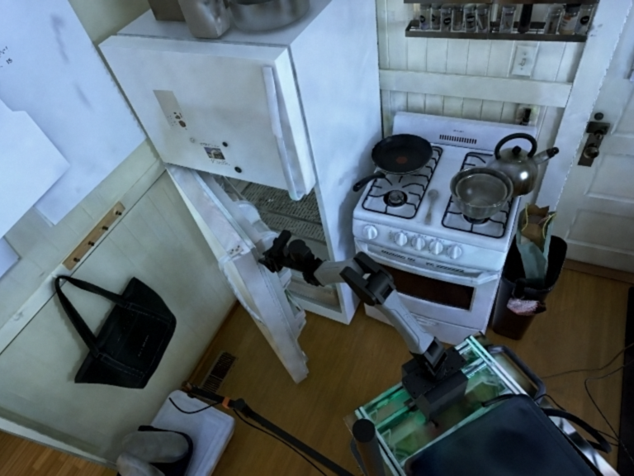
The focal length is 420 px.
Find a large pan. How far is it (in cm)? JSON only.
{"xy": [259, 19], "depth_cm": 123.7}
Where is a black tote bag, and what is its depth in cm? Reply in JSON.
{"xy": [148, 321], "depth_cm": 186.6}
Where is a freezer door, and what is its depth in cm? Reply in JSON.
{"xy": [266, 140], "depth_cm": 140.9}
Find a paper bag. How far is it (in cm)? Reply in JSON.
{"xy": [540, 227], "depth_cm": 176.8}
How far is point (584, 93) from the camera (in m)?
1.60
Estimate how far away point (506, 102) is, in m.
1.79
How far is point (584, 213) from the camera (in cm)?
218.7
